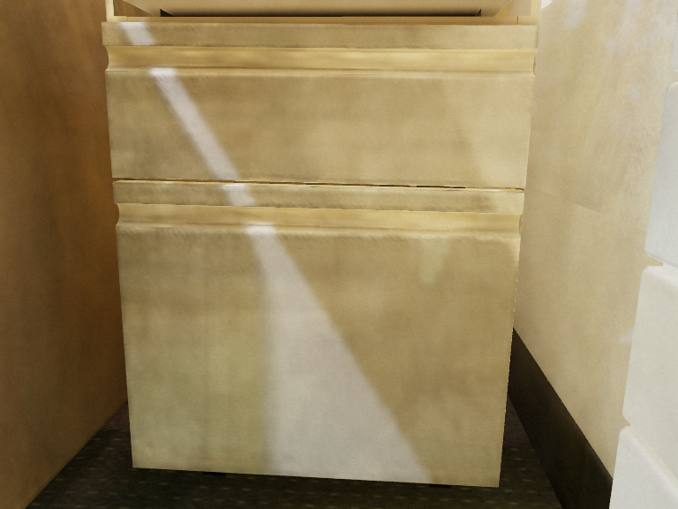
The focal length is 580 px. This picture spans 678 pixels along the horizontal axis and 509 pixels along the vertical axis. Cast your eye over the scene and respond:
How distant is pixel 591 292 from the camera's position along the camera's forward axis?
641mm

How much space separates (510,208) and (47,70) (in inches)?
18.63

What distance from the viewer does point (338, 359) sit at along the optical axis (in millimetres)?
577

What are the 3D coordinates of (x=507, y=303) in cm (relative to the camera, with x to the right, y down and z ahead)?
(16.0, 4.7, 55.3)

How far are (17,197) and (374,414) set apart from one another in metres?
0.401

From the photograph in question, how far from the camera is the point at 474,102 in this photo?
20.27 inches

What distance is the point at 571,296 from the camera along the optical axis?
708mm

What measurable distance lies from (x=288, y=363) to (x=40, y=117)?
1.132ft

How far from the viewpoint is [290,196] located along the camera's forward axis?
544 millimetres

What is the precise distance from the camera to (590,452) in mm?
627

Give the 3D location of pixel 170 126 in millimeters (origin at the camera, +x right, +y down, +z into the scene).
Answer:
(-155, -118, 538)

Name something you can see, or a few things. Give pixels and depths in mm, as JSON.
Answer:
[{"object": "drawer", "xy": [362, 370], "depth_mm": 578}]

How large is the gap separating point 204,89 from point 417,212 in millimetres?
225

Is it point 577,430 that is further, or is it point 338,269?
point 577,430

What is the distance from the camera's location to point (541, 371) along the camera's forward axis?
821 mm

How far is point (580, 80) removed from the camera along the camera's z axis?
2.307 feet

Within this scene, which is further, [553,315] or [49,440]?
[553,315]

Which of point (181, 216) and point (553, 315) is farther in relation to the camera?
point (553, 315)
